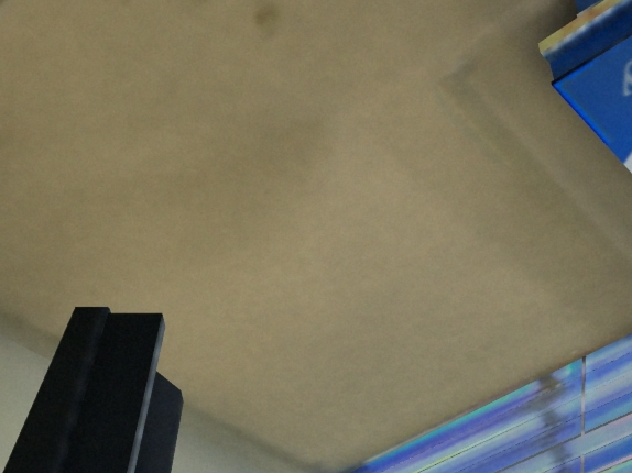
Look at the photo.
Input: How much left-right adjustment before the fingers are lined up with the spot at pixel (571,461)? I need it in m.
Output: Roughly 0.067m to the right.
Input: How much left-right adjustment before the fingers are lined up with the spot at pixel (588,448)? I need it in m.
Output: Roughly 0.073m to the right.
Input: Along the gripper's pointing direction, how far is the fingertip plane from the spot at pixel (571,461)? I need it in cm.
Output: 6.9cm from the fingertips.
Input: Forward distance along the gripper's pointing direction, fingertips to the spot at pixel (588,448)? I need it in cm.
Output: 7.1cm more.
